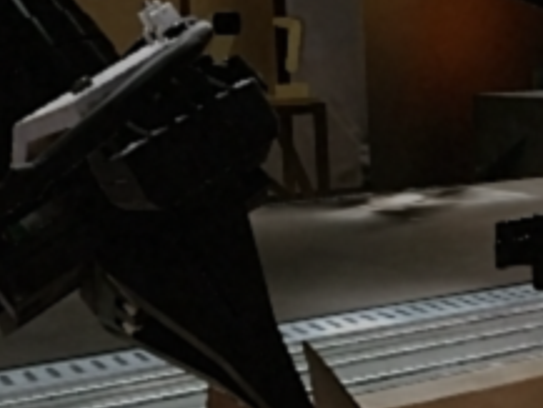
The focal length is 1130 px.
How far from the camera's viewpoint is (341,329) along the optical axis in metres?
0.615

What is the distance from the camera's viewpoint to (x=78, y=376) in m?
0.555

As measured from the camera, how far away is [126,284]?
31.9 cm

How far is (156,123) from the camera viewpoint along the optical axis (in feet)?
0.858

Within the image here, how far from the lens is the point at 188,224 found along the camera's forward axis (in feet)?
1.070

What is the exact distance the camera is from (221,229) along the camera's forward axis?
1.081 ft

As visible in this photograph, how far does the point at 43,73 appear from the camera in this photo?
34.2 centimetres

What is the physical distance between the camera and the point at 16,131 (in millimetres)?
305

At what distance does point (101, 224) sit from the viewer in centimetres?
32.2
